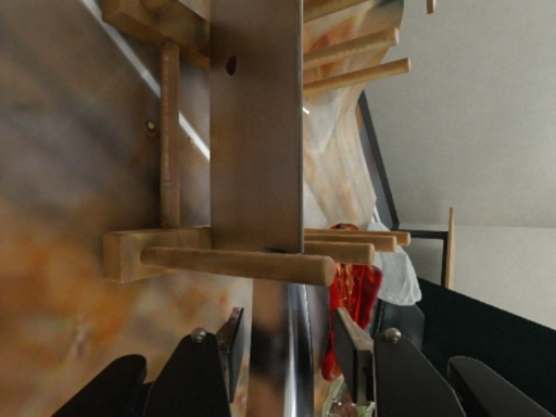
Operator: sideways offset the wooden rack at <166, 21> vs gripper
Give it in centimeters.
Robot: left: 6 cm
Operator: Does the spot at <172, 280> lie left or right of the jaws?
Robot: left
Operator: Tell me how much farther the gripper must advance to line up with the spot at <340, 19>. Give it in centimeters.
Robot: 14 cm
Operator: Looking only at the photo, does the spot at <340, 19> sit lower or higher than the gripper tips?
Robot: higher
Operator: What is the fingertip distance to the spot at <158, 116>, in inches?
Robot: 5 in
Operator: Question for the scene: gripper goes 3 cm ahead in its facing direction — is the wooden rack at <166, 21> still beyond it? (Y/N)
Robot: N
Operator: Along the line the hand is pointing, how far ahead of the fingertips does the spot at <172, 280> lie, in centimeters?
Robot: 3 cm
